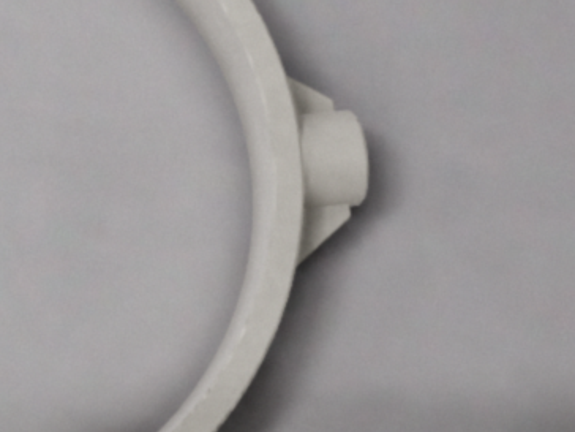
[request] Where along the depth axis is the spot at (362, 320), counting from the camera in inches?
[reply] 8.2in
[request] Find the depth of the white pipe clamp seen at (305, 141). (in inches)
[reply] 7.6in
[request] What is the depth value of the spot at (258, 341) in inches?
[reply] 7.2in
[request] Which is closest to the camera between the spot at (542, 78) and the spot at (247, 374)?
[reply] the spot at (247, 374)
